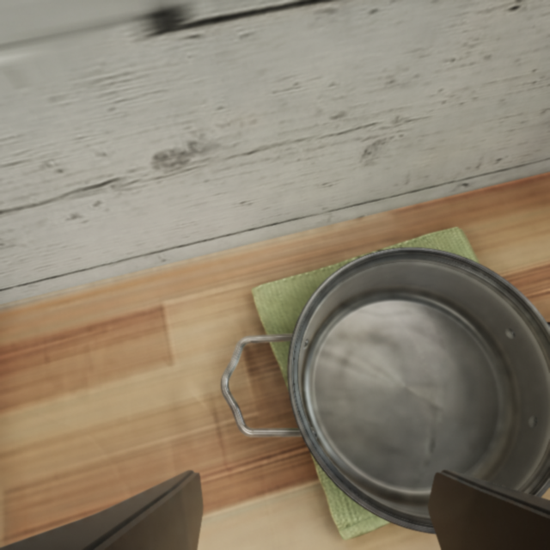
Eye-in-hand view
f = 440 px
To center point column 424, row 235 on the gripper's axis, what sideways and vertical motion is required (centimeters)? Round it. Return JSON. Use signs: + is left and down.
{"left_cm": -6, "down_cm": 0}
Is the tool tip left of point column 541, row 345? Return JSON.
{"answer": true}
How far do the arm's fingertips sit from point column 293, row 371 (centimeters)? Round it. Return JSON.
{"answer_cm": 7}
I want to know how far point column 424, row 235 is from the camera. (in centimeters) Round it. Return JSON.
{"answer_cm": 21}
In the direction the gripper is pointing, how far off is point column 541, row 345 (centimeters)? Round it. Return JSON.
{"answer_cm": 7}
